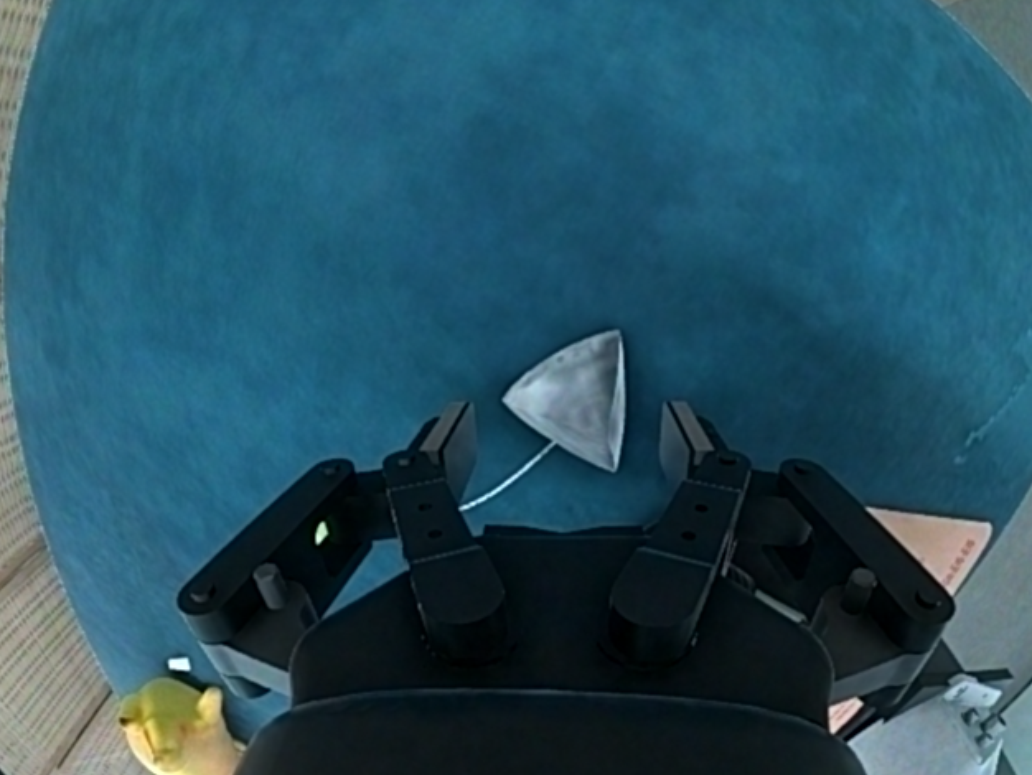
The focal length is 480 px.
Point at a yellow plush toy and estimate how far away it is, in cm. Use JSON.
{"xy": [173, 736], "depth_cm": 21.9}
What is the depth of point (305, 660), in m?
0.055
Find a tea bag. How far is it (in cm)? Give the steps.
Location: (572, 378)
Edge pixels: (504, 400), (624, 400)
Size in pixels = 624 - 504 = 120 px
Real size: about 4.5 cm
Depth = focal length * real size / size in pixels = 480 * 4.5 / 120 = 18.0 cm
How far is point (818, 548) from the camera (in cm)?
8.5
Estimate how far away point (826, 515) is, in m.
0.085
